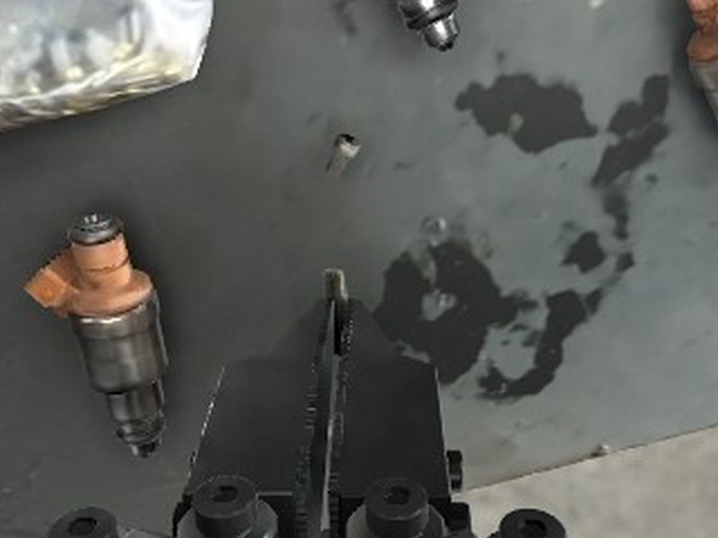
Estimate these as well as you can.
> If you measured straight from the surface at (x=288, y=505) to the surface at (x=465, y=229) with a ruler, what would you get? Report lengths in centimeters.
I'd say 15.6 cm.
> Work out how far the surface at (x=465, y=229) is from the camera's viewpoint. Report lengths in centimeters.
Depth: 23.8 cm.
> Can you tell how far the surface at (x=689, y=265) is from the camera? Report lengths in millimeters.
It's roughly 242 mm from the lens.
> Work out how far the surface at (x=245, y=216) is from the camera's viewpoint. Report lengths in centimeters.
It's 23.7 cm away.
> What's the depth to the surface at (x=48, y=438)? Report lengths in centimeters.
Roughly 27.2 cm.
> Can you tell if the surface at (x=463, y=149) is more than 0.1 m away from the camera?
Yes.
